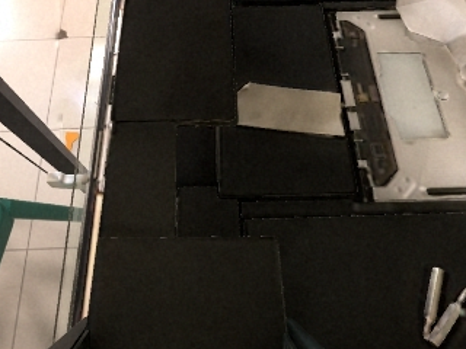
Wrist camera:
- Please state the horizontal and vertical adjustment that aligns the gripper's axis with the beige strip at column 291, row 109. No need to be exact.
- 5 cm to the right, 4 cm up
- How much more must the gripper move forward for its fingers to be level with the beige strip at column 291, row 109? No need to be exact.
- About 10 cm
